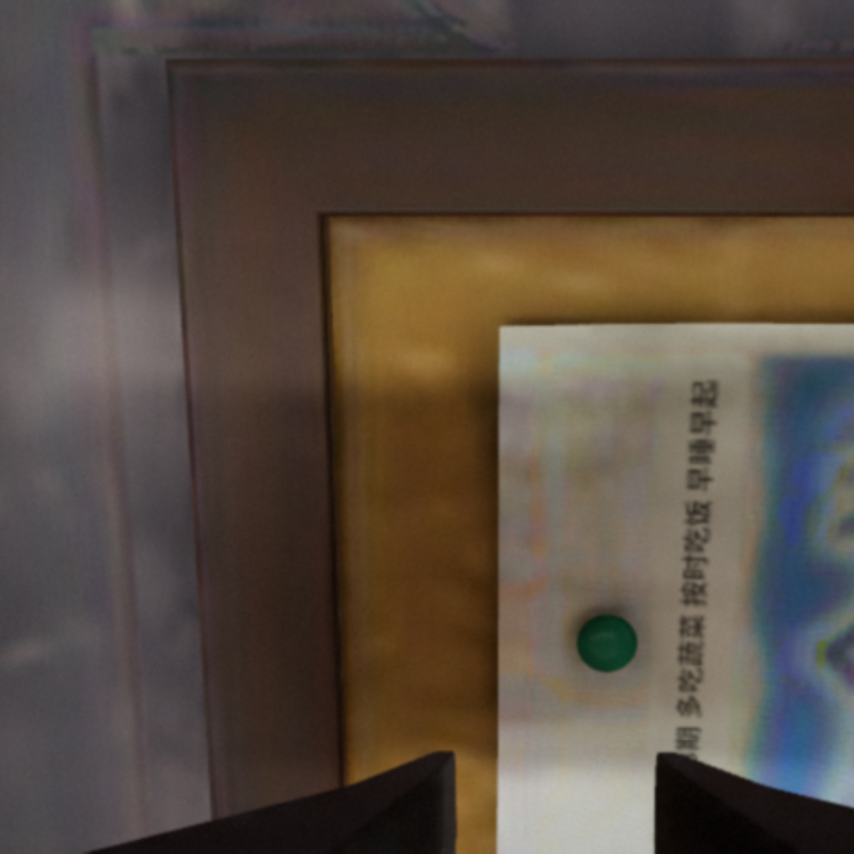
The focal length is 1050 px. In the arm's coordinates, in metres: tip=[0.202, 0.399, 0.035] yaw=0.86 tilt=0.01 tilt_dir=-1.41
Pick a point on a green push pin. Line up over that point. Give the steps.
Green push pin: at (612, 641)
Going straight down, the gripper lands at: (554, 630)
Gap right in the picture ≈ 0.011 m
Gap up in the picture ≈ 0.000 m
Picture right, in the arm's axes = (cos(yaw), sin(yaw)) = (cos(0.86), sin(0.86)) = (0.652, 0.758)
Picture up, in the arm's axes = (-sin(yaw), cos(yaw)) = (-0.758, 0.652)
Move = gap right × picture right + gap up × picture up = 0.011 × (0.652, 0.758) + 0.000 × (-0.758, 0.652) = (0.007, 0.008) m
New position = tip + move = (0.202, 0.399) + (0.007, 0.008) = (0.209, 0.407) m
Distance to move = √(0.007² + 0.008²) = 0.011 m
Lined up before the move (within 0.02 m)? 0.011 < 0.02, so yes
